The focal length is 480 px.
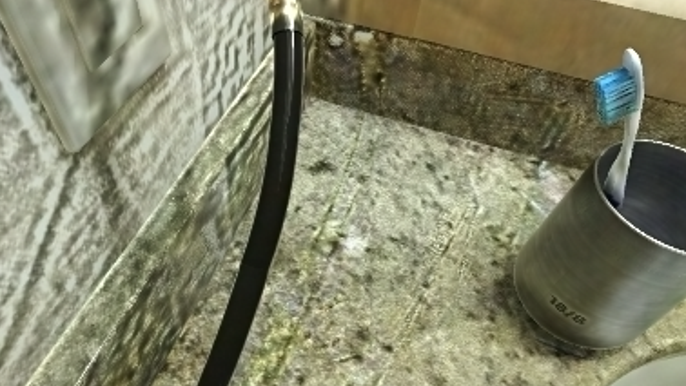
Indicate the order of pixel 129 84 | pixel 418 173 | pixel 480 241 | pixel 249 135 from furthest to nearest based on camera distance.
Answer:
pixel 418 173
pixel 480 241
pixel 249 135
pixel 129 84

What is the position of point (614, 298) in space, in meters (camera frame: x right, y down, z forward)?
(0.144, 0.057, 0.254)

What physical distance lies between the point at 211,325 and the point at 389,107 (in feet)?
0.798

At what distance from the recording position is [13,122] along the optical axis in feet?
0.492

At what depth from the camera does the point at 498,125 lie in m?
0.409

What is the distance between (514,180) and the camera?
40.1cm

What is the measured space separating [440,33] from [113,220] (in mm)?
267

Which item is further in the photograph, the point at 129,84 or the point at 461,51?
the point at 461,51

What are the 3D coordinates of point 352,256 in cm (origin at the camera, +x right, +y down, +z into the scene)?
(0.7, 4.6, 33.4)

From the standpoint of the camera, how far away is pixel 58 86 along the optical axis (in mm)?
157

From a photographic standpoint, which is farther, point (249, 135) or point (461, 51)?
point (461, 51)

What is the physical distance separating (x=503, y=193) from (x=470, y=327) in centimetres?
12.9

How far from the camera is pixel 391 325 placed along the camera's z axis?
0.989 ft

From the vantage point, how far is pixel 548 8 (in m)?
0.333

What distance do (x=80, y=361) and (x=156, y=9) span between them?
15.1 cm

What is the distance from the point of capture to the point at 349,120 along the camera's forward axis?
0.429m

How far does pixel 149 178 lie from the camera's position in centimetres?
23.9
